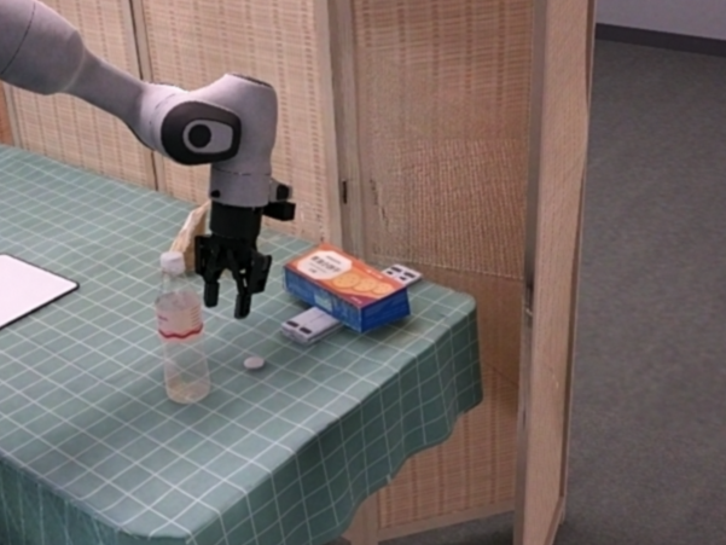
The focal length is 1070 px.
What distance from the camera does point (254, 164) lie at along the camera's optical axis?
1501mm

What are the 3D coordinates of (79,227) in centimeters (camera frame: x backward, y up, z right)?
(-205.3, 8.6, -54.6)

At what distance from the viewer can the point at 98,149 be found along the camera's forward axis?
7.399ft

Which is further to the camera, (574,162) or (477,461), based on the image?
(477,461)

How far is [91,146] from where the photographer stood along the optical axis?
2268 millimetres

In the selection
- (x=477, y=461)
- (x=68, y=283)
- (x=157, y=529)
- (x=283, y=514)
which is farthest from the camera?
(x=477, y=461)

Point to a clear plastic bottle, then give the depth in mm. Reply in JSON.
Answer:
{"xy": [174, 305], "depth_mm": 1456}

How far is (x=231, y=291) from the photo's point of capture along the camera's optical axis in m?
1.80

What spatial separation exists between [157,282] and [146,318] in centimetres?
11.7

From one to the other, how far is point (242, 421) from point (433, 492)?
34.22 inches

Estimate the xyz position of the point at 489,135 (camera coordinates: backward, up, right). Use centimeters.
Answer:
(-191.4, 24.2, 22.5)

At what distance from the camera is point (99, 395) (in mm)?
1554

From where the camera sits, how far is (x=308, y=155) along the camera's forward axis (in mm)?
1886

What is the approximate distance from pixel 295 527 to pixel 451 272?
0.71m

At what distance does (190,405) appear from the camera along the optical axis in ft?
4.99

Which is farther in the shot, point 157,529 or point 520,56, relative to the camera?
point 520,56

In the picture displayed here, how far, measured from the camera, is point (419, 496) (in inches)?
88.41

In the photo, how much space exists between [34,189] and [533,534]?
4.021 feet
